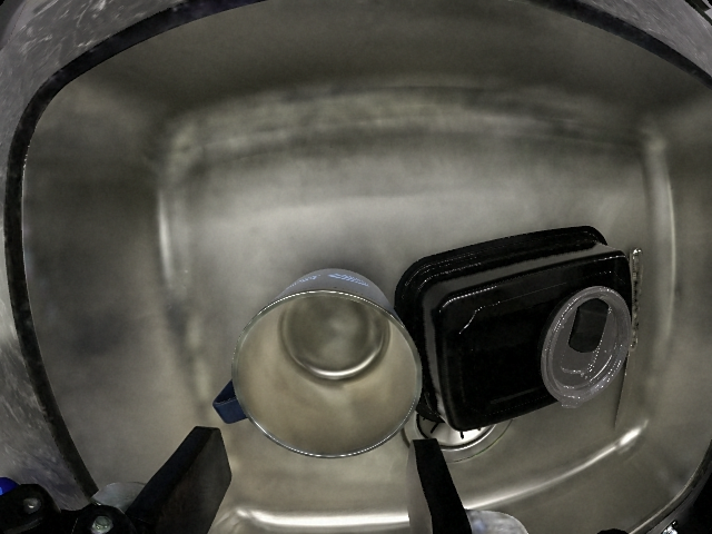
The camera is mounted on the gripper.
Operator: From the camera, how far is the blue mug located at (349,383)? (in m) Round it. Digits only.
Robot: 0.21
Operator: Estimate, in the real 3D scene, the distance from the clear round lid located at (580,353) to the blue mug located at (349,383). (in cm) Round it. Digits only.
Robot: 18
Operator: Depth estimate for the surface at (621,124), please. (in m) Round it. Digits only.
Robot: 0.21
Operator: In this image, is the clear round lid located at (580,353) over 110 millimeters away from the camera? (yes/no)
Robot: Yes.
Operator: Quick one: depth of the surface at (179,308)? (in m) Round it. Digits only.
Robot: 0.22
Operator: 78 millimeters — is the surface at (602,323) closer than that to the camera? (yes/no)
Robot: No.
